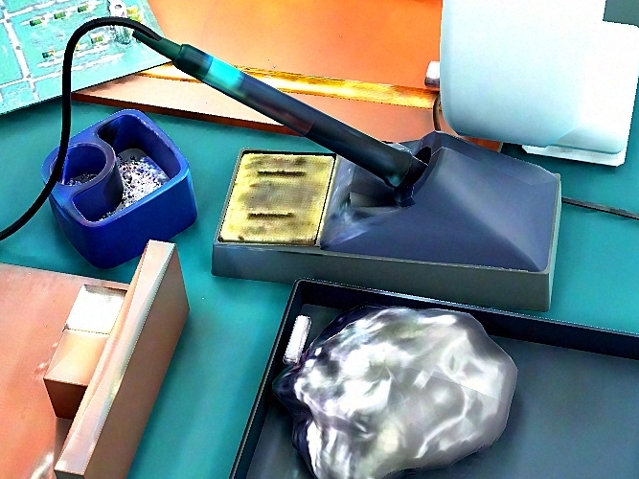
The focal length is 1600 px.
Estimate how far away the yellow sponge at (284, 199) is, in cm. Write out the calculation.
Actual size ≈ 5.8 cm
Endpoints: (230, 197), (325, 201)
Size in pixels = √((325 − 230)² + (201 − 197)²) = 95 px
Distance from the camera = focal length × actual size / size in pixels = 1600 × 5.8 / 95 = 97.7 cm
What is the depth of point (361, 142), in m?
0.891
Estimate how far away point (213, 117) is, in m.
1.017
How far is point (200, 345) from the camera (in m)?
0.911
